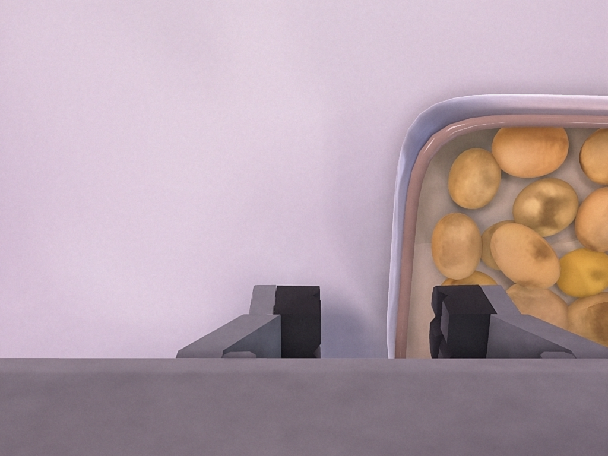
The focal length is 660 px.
> Distance of the peeled nut kernel at (x=452, y=259) from the lens? Roughly is fine.
18 cm
> Quick check: how far is the spot at (x=340, y=452) from the spot at (x=462, y=268)? Roughly is fine.
12 cm
> Tell me the distance from the viewpoint to the spot at (x=572, y=342). Roughly is fine.
12 cm
> how far the spot at (x=249, y=399) from the peeled nut kernel at (x=452, y=259)
Roughly is fine.
11 cm
> Is the spot at (x=561, y=446) or is the spot at (x=462, y=268) the farther one from the camera?
the spot at (x=462, y=268)
> Let me know the depth of the spot at (x=340, y=452). Roughly is fine.
8 cm
> Work out how far the spot at (x=582, y=97) is from the camera's viewpoint. Roughly is fine.
17 cm
> Is the spot at (x=491, y=356) at a shallower depth than the spot at (x=249, y=399)? Return a boolean.
false
